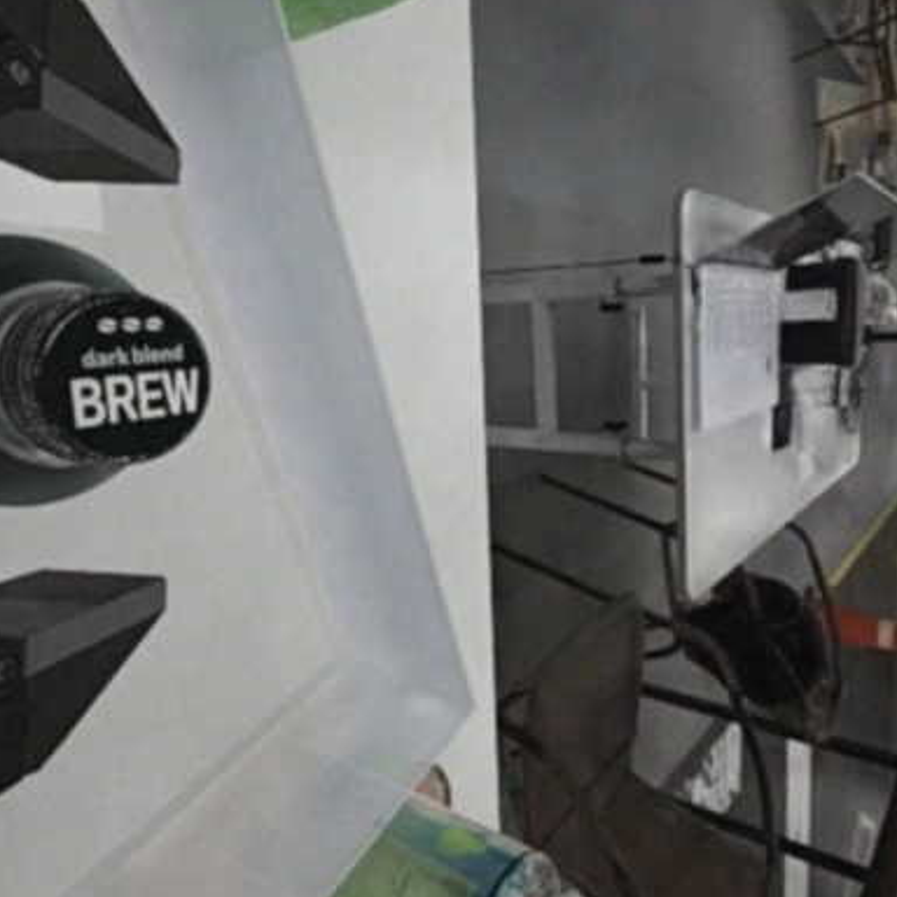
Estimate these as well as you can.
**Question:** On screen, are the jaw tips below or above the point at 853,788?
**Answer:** Above.

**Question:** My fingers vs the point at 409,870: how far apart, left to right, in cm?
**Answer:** 2.9 right

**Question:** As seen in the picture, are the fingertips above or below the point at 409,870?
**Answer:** Above.

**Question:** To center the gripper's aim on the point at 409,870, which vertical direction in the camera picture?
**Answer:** down

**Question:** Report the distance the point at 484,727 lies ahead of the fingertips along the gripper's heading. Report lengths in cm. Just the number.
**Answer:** 33.7

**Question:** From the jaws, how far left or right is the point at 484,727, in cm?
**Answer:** 2.6 right

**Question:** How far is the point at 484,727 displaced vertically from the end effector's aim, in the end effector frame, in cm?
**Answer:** 22.7 down

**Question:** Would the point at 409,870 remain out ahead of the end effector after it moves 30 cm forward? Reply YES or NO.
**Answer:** NO.

